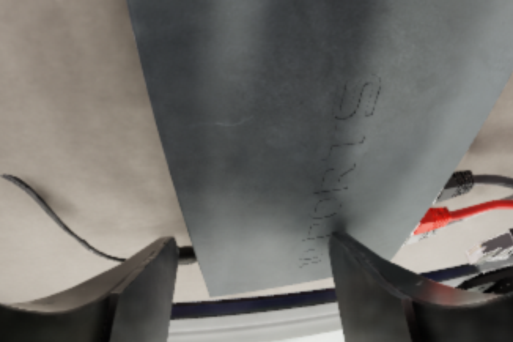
Is the fingertip distance to point (x=236, y=334) shorter than 60 cm?
=> Yes.
Project the fingertip-to-point (x=419, y=254) vector onto the approach axis: how long is it? Roughly is fine.
=> About 6 cm.
